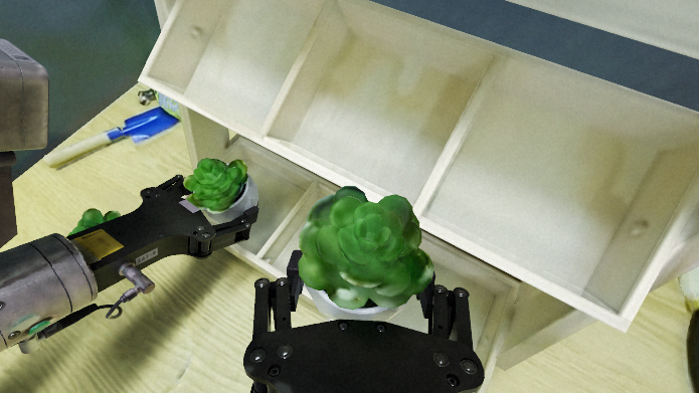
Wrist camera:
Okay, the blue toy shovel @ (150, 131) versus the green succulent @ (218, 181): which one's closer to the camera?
The green succulent
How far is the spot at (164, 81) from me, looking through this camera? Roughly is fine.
28 centimetres
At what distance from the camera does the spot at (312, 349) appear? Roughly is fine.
12 centimetres
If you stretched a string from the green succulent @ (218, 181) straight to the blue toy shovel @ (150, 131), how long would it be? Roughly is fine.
29 centimetres
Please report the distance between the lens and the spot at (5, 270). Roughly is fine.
18 centimetres
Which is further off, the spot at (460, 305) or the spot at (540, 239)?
The spot at (540, 239)
